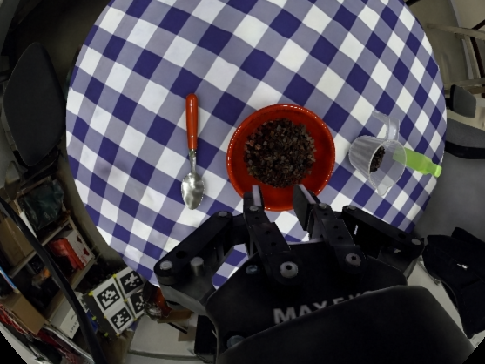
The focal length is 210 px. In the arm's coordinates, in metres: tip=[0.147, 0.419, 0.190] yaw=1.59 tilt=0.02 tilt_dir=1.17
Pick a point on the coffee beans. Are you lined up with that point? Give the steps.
Coffee beans: at (252, 154)
Where the gripper would land: (257, 148)
Offset right in the image: about -0.007 m
Offset up in the image: about -0.010 m
Image right, in the arm's axes = (cos(yaw), sin(yaw)) = (cos(1.59), sin(1.59)) = (-0.019, 1.000)
Image up, in the arm's axes = (-sin(yaw), cos(yaw)) = (-1.000, -0.019)
Move = offset right * image right + offset up * image up = -0.007 * (-0.019, 1.000) + (-0.010) * (-1.000, -0.019) = (0.010, -0.007) m
New position = tip + move = (0.147, 0.419) + (0.010, -0.007) = (0.157, 0.412) m
Distance to move = sqrt(0.010^2 + (-0.007)^2) = 0.012 m
Lined up (within 0.02 m)? 0.012 < 0.02, so yes
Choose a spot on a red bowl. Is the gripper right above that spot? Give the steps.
Red bowl: at (280, 198)
Where the gripper would land: (257, 148)
Offset right in the image: about 0.038 m
Offset up in the image: about -0.080 m
Image right, in the arm's axes = (cos(yaw), sin(yaw)) = (cos(1.59), sin(1.59)) = (-0.019, 1.000)
Image up, in the arm's axes = (-sin(yaw), cos(yaw)) = (-1.000, -0.019)
Move = offset right * image right + offset up * image up = 0.038 * (-0.019, 1.000) + (-0.080) * (-1.000, -0.019) = (0.079, 0.040) m
New position = tip + move = (0.147, 0.419) + (0.079, 0.040) = (0.226, 0.459) m
Distance to move = sqrt(0.079^2 + 0.040^2) = 0.089 m
Lined up (within 0.02 m)? 0.089 >= 0.02, so no
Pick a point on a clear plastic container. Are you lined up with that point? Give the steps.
Clear plastic container: at (360, 158)
Where the gripper would land: (257, 148)
Offset right in the image: about 0.167 m
Offset up in the image: about -0.007 m
Image right, in the arm's axes = (cos(yaw), sin(yaw)) = (cos(1.59), sin(1.59)) = (-0.019, 1.000)
Image up, in the arm's axes = (-sin(yaw), cos(yaw)) = (-1.000, -0.019)
Move = offset right * image right + offset up * image up = 0.167 * (-0.019, 1.000) + (-0.007) * (-1.000, -0.019) = (0.004, 0.167) m
New position = tip + move = (0.147, 0.419) + (0.004, 0.167) = (0.151, 0.586) m
Distance to move = sqrt(0.004^2 + 0.167^2) = 0.167 m
Lined up (within 0.02 m)? 0.167 >= 0.02, so no
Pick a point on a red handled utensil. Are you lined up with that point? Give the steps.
Red handled utensil: at (195, 187)
Where the gripper would land: (257, 148)
Offset right in the image: about -0.106 m
Offset up in the image: about -0.072 m
Image right, in the arm's axes = (cos(yaw), sin(yaw)) = (cos(1.59), sin(1.59)) = (-0.019, 1.000)
Image up, in the arm's axes = (-sin(yaw), cos(yaw)) = (-1.000, -0.019)
Move = offset right * image right + offset up * image up = -0.106 * (-0.019, 1.000) + (-0.072) * (-1.000, -0.019) = (0.074, -0.105) m
New position = tip + move = (0.147, 0.419) + (0.074, -0.105) = (0.221, 0.314) m
Distance to move = sqrt(0.074^2 + (-0.105)^2) = 0.128 m
Lined up (within 0.02 m)? 0.128 >= 0.02, so no
